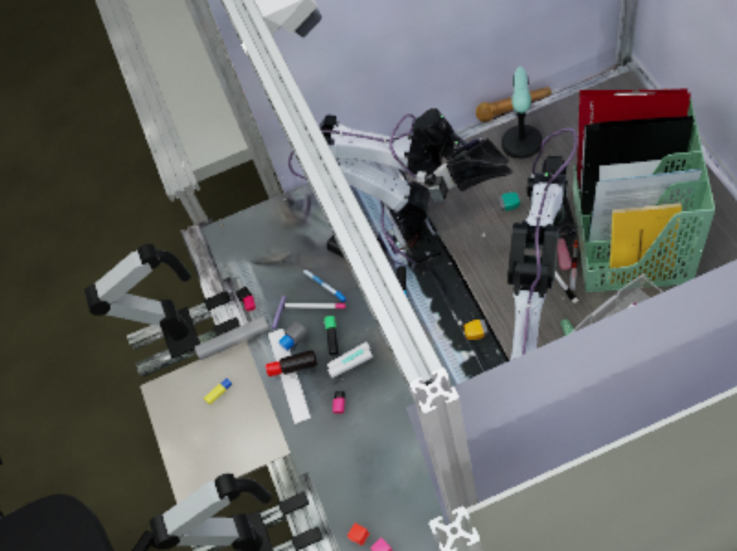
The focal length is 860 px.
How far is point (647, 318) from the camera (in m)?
1.02
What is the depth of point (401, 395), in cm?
200.9
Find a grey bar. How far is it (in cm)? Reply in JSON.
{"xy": [214, 344], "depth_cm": 211.5}
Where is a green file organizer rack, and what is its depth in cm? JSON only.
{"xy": [701, 201], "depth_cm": 189.6}
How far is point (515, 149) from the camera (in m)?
2.28
